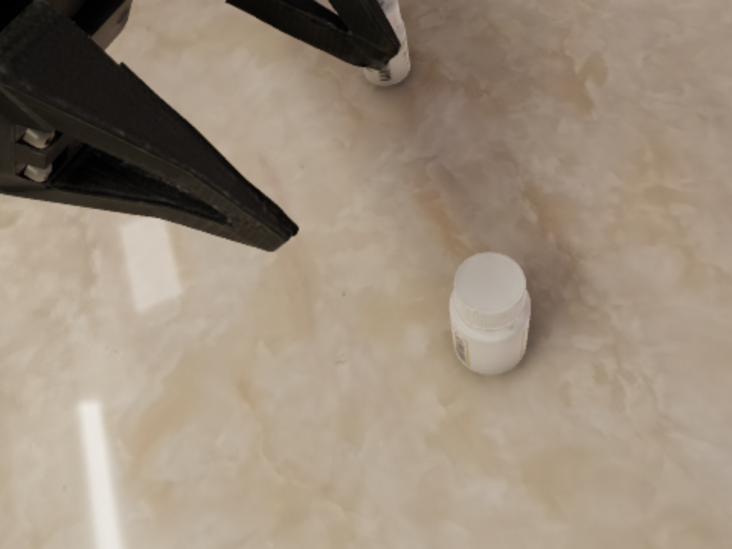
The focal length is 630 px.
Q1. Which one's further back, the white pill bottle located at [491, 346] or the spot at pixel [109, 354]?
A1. The spot at pixel [109, 354]

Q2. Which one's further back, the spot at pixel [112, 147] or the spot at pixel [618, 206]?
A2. The spot at pixel [618, 206]

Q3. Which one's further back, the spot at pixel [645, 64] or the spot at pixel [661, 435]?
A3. The spot at pixel [645, 64]

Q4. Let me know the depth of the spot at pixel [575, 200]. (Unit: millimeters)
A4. About 327 millimetres

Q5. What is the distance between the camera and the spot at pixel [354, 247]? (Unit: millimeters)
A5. About 336 millimetres

